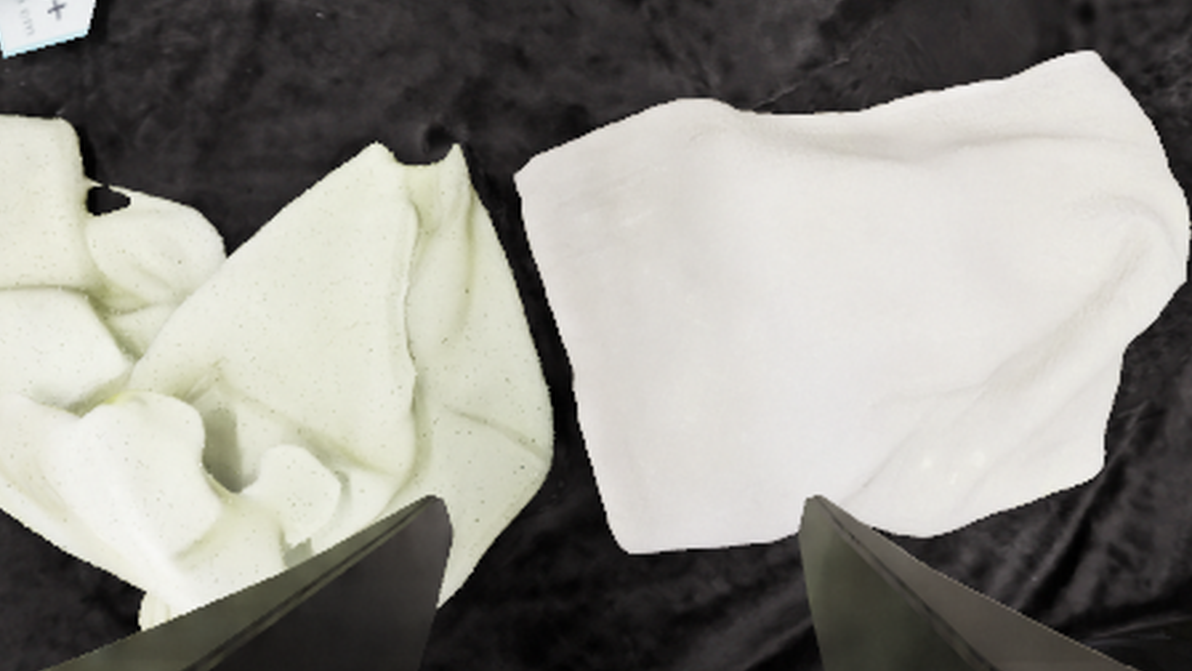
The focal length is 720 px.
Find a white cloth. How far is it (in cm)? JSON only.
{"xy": [725, 328], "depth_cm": 29.7}
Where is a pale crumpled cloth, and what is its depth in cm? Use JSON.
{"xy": [81, 430], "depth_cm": 25.1}
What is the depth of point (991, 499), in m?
0.297
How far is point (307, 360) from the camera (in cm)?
28.9
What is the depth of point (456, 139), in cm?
31.5
